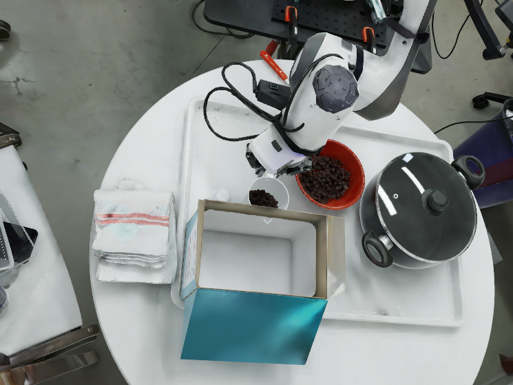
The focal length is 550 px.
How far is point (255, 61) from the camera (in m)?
1.280
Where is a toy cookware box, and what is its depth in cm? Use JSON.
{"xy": [275, 266], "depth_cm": 112.3}
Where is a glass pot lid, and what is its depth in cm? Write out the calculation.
Pixel: (434, 210)
Edges: (385, 166), (467, 248)
Span in pixels = √((467 - 385)² + (248 - 166)²) = 116 px
Actual span ≈ 24.4 cm
Distance from the camera = focal length · actual span / span in pixels = 550 · 24.4 / 116 = 115.7 cm
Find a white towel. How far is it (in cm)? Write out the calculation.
Pixel: (126, 219)
Edges: (133, 282), (136, 190)
Span in pixels = √((136 - 133)² + (282 - 190)²) = 92 px
Actual span ≈ 17.7 cm
Distance from the camera = focal length · actual span / span in pixels = 550 · 17.7 / 92 = 105.8 cm
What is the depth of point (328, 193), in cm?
122.0
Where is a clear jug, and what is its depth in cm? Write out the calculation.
Pixel: (274, 186)
Edges: (250, 186), (287, 191)
Span in pixels = √((287 - 250)² + (191 - 186)²) = 37 px
Actual span ≈ 7.5 cm
Distance from the camera = focal length · actual span / span in pixels = 550 · 7.5 / 37 = 111.5 cm
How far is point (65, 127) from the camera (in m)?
1.849
